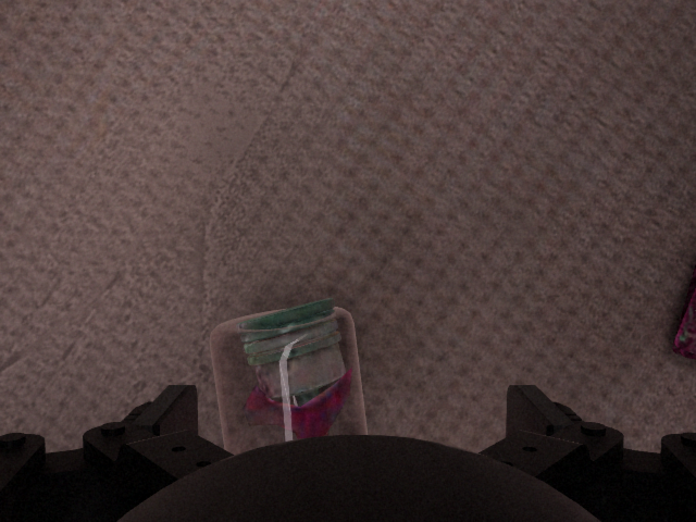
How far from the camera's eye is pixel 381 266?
0.30 metres

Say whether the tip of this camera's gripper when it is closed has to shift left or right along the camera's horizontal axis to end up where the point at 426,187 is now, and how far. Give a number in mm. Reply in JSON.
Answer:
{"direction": "right", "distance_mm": 33}

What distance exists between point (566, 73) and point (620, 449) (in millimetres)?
197

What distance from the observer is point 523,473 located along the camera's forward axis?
2.64 inches

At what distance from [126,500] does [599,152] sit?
0.24m

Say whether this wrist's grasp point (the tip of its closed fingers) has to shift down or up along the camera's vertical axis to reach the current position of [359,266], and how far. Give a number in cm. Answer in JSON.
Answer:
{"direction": "up", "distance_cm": 4.1}

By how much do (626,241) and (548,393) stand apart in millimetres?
75

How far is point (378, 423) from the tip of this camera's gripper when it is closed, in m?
0.11

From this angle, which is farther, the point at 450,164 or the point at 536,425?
the point at 450,164

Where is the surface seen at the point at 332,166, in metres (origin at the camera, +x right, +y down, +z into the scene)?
(-0.007, -0.041, 0.294)

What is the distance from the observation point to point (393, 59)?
29.0cm

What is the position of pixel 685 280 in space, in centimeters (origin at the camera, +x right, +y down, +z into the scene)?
(14.8, 0.8, 29.9)

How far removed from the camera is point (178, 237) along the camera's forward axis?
0.30 meters

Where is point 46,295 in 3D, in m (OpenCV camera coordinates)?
(-0.132, 0.015, 0.298)

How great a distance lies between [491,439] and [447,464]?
0.26m

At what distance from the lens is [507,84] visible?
0.29 meters

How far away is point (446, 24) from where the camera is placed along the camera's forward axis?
28.9cm

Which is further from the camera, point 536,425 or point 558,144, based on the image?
point 558,144

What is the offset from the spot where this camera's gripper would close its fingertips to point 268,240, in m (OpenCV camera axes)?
(-0.036, -0.052, 0.102)

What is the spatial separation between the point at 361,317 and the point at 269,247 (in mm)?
51

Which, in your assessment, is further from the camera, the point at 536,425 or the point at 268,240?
the point at 268,240

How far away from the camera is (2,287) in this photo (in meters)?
0.30

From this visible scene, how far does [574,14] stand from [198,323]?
8.23 inches

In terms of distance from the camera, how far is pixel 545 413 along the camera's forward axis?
159 millimetres

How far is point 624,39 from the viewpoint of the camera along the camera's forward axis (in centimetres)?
29.0
